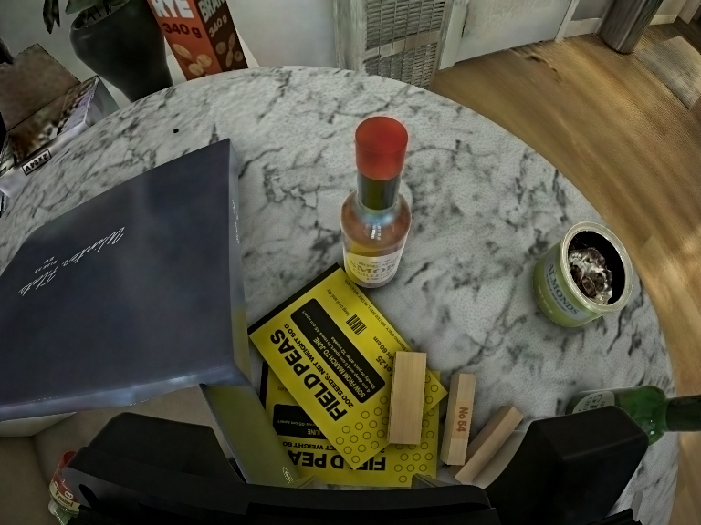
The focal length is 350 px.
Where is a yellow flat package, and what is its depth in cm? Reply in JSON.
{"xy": [331, 324], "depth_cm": 29.8}
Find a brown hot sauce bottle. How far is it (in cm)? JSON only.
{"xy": [364, 219], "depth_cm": 21.5}
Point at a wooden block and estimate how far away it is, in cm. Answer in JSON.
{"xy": [412, 412], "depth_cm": 25.6}
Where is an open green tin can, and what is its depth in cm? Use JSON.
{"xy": [612, 257], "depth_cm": 27.2}
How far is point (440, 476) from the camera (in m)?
0.25
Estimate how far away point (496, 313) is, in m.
0.30
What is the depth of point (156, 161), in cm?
37.6
